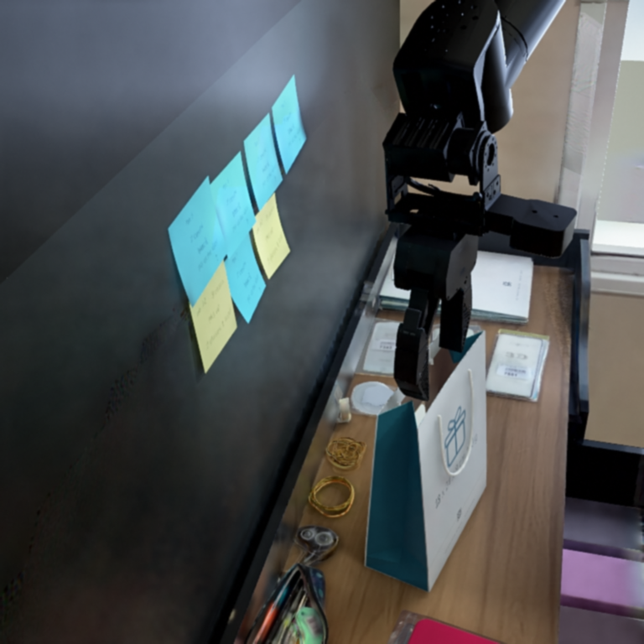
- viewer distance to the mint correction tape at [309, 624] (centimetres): 90.2
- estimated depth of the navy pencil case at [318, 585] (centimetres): 93.8
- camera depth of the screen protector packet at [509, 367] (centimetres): 126.4
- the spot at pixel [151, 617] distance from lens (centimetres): 71.8
